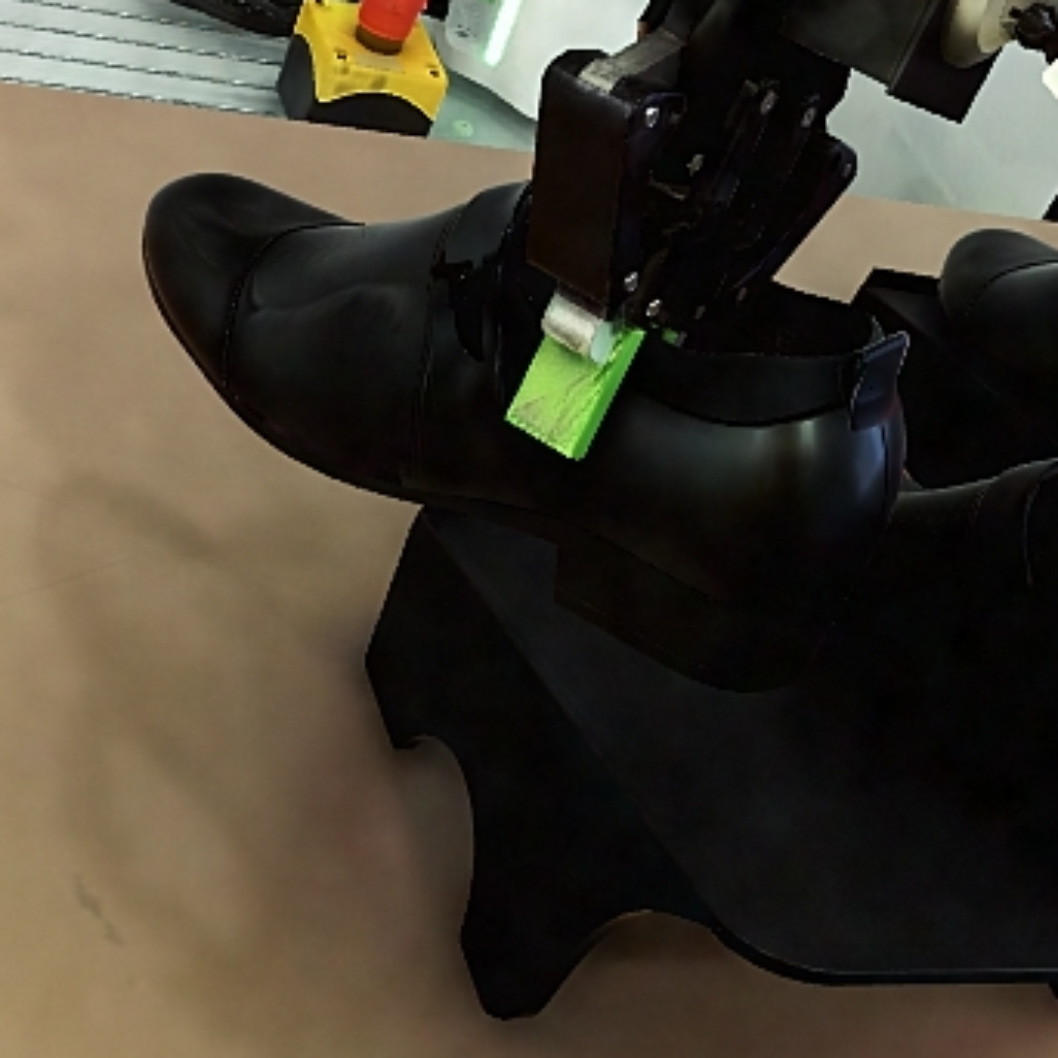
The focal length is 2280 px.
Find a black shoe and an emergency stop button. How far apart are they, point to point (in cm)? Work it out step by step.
Black shoe: pixel (700, 580), depth ≈ 59.2 cm
Emergency stop button: pixel (378, 85), depth ≈ 127.3 cm
Offset across the image ≈ 29.2 cm
Depth offset = 127.3 - 59.2 = 68.1 cm
Distance = √(offset across the image² + depth offset²) = √(29.2² + 68.1²) = 74.1 cm
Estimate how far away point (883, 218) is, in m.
1.157
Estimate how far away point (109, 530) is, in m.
0.796
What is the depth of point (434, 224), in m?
0.650
